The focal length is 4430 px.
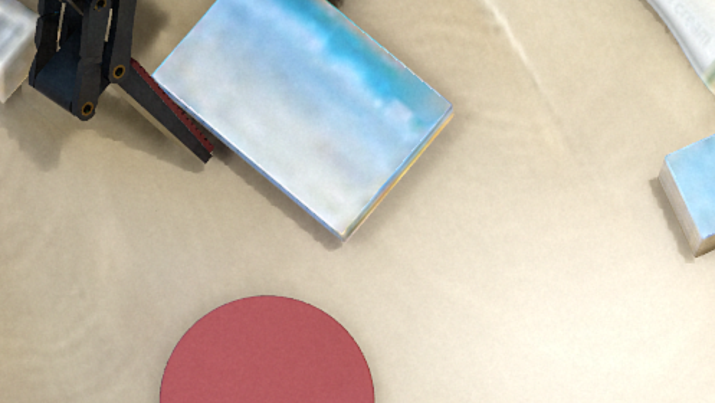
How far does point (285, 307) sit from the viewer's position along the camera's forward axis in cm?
183.6

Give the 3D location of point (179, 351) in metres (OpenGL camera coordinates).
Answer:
(-0.074, -0.062, -1.832)

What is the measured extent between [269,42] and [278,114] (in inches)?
1.19

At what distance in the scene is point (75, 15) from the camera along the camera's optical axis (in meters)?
1.779

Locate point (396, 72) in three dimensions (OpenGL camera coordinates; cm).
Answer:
(1.6, 5.3, -182.9)

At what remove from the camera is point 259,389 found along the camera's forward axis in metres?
1.830

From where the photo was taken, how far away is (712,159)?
1.812 m

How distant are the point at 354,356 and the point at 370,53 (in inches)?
4.92

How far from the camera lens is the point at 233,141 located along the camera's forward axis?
5.977 feet

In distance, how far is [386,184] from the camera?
1.824 m

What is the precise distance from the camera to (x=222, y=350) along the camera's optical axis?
1.832 meters

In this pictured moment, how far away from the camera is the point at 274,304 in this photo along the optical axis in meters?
1.836

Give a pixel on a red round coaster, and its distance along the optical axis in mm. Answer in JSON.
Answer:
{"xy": [246, 393], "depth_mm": 1830}

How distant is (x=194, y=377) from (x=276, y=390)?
0.034 meters
